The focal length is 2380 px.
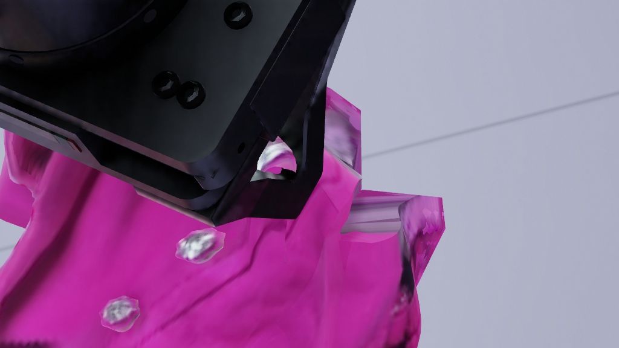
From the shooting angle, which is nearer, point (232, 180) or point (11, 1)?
point (11, 1)

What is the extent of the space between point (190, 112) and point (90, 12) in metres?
0.028

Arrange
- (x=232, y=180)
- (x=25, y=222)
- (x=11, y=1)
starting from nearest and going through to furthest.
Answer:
1. (x=11, y=1)
2. (x=232, y=180)
3. (x=25, y=222)

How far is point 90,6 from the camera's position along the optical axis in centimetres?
45.8

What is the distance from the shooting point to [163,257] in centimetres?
56.3

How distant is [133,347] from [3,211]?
0.078m

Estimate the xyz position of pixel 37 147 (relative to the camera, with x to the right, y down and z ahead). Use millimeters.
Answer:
(-68, -7, 596)

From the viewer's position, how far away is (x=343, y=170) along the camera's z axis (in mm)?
611

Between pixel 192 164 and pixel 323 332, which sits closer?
pixel 192 164

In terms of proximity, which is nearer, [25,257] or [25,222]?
[25,257]

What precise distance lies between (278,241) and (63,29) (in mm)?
114

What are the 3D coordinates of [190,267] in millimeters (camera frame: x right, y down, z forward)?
(-28, 22, 561)

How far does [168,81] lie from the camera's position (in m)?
0.470

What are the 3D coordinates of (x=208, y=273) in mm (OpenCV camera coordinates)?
(-24, 24, 561)

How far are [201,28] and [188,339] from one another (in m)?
0.111

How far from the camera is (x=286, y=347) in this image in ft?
1.845

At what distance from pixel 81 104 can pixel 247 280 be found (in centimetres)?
10.0

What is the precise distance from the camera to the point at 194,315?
1.840ft

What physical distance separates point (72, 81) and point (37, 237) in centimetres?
10.8

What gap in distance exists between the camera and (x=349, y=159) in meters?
0.632

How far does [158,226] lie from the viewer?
1.850 feet

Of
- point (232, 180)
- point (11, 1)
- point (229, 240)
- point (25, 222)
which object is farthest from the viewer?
point (25, 222)

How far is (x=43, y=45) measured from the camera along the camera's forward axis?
1.530 feet
